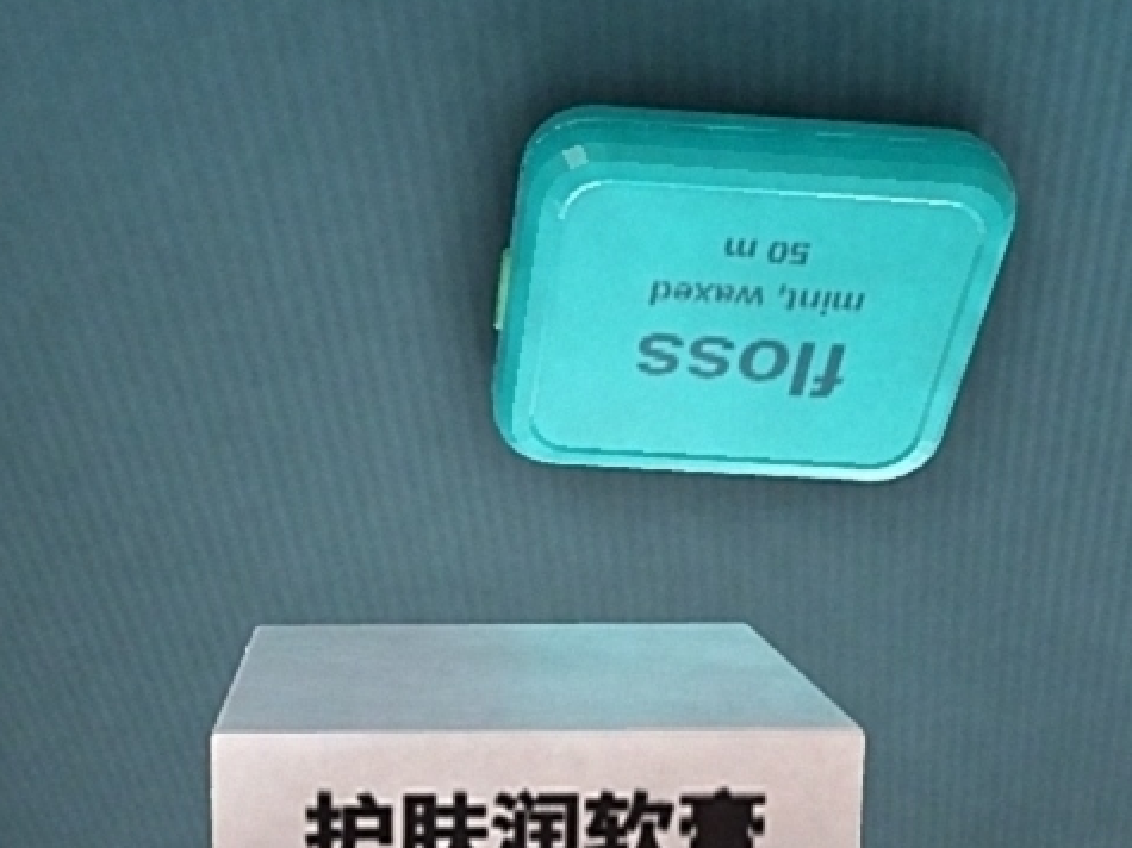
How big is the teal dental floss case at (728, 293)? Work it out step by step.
True size ≈ 5.2 cm
Edges: (500, 279), (984, 310)
Size in the image = sqrt((984 - 500)^2 + (310 - 279)^2) = 485 px
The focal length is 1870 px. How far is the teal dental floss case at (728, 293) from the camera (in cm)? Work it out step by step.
Depth = focal length * true size / size in the image = 1870 * 5.2 / 485 = 20.0 cm
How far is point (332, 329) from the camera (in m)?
0.218
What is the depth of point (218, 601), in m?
0.247
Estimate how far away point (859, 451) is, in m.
0.215
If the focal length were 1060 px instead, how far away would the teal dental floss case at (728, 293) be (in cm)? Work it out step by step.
Depth = focal length * true size / size in the image = 1060 * 5.2 / 485 = 11.4 cm
